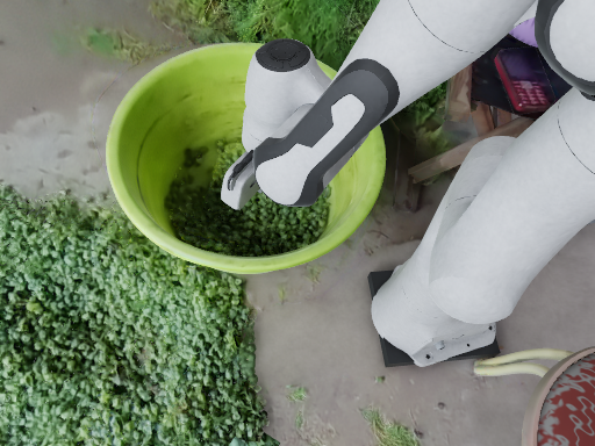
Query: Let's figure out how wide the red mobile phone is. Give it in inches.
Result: Best guess: 2.6 in.
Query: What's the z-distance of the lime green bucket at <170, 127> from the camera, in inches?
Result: Its depth is about 38.6 in.
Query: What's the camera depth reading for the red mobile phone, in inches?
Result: 30.9 in or so.
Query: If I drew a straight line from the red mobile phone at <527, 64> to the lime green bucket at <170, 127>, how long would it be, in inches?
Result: Around 24.8 in.
